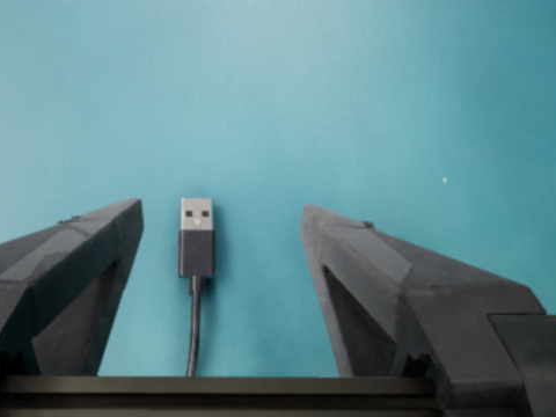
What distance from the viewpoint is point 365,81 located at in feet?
0.78

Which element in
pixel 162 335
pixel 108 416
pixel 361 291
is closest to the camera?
pixel 108 416

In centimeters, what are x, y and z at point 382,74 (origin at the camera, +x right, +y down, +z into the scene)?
(4.6, -5.9, 23.9)

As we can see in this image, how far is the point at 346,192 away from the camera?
0.22 metres

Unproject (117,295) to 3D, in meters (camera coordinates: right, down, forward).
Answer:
(-0.043, 0.024, 0.144)

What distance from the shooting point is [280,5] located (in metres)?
0.24

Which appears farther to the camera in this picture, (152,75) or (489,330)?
(152,75)

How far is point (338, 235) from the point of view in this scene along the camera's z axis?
0.431 feet

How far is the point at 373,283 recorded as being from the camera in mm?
108

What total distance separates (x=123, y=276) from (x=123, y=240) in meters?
0.01

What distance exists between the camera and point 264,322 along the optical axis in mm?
205

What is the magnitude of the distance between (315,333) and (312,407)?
0.12 meters

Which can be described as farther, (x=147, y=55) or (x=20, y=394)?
(x=147, y=55)

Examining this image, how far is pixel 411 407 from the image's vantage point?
9.0cm

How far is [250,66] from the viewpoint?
0.766ft

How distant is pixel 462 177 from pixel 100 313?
16.1 centimetres

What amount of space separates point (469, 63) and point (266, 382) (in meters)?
0.20

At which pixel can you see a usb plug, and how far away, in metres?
(204, 255), 0.202 metres
